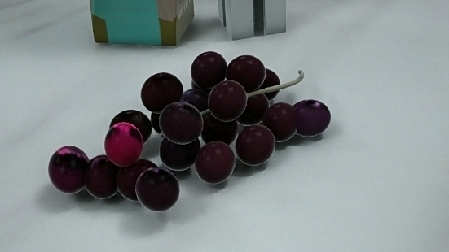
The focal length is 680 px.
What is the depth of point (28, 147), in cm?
34.9
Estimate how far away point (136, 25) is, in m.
0.436
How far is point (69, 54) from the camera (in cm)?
44.0
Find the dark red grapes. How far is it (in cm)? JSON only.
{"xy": [136, 175], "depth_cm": 29.4}
